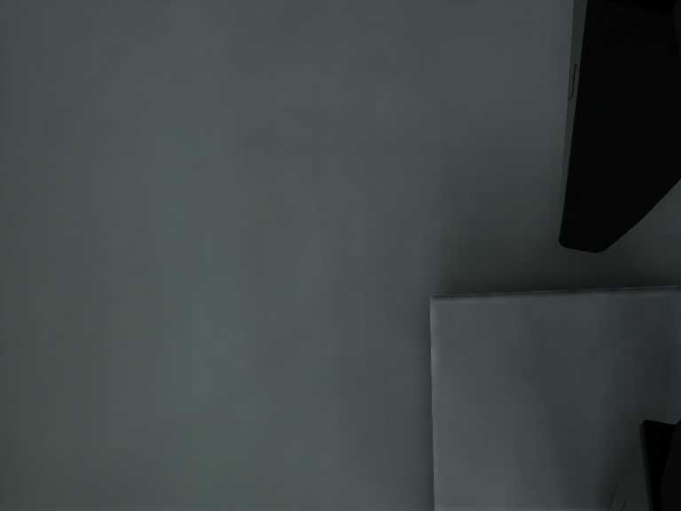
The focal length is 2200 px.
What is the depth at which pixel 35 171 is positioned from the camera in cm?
53.8

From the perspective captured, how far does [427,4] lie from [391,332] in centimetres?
9.8

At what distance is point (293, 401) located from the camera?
0.496 metres

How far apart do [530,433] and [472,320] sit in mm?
30

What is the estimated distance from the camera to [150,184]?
0.533 metres

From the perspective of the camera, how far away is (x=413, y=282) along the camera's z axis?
1.677 ft

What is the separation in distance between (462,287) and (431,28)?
0.079 m

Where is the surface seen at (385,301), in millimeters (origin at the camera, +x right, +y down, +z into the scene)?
(10, 11, 509)

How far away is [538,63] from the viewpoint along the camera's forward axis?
1.788 feet

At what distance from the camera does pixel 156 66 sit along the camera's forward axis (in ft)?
1.818

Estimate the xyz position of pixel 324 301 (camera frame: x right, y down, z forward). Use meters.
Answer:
(-0.004, 0.011, 0.510)

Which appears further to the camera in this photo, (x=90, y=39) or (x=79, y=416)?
(x=90, y=39)

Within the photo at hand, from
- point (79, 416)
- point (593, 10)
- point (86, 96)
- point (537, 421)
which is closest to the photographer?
point (593, 10)

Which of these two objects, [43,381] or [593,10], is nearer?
[593,10]

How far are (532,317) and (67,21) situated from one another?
0.532 ft

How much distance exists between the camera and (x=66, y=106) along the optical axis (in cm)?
54.9

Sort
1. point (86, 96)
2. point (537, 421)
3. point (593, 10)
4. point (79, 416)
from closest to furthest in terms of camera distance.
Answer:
1. point (593, 10)
2. point (537, 421)
3. point (79, 416)
4. point (86, 96)

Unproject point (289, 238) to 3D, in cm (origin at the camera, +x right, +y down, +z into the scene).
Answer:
(-1.2, -0.4, 52.1)

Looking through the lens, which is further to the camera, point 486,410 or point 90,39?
point 90,39

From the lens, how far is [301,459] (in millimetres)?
487

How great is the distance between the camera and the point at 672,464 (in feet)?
1.172

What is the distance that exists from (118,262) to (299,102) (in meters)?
0.062

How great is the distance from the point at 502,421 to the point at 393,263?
68mm
